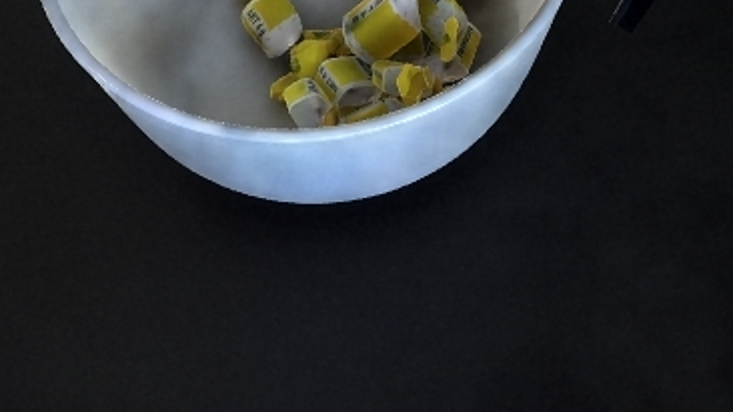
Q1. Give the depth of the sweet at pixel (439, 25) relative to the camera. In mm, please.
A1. 689 mm.

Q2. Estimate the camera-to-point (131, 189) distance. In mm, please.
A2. 701 mm.

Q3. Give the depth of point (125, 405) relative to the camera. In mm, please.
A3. 660 mm.

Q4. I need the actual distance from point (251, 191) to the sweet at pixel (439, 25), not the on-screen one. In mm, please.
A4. 80 mm.

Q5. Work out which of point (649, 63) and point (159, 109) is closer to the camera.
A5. Point (159, 109).

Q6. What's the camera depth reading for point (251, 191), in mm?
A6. 660 mm.

